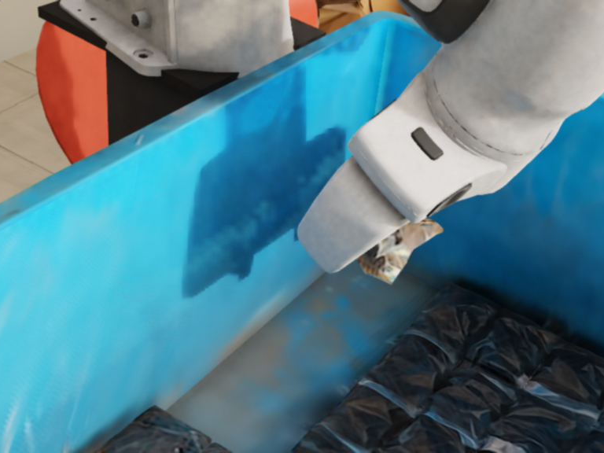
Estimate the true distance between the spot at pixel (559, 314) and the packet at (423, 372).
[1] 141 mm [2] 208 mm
1
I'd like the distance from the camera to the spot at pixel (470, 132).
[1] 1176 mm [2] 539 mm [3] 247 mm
2
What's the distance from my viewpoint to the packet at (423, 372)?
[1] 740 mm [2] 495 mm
1
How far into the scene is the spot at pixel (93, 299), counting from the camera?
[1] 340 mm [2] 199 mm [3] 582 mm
3
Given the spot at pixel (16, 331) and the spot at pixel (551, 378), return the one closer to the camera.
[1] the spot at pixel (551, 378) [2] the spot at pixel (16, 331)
2
